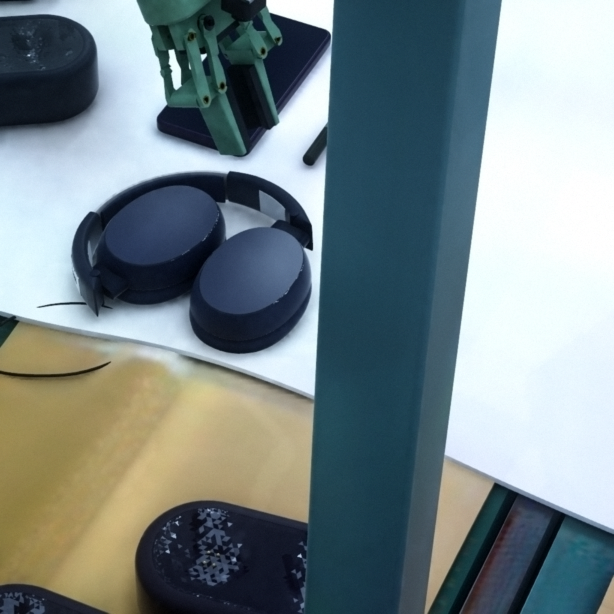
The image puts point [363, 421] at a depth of 0.65 m.
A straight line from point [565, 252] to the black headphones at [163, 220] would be 0.30 m long.
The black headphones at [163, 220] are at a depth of 1.35 m.
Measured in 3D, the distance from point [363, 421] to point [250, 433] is 0.62 m.
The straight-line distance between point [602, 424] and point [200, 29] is 0.38 m.
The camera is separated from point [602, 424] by 1.28 m.
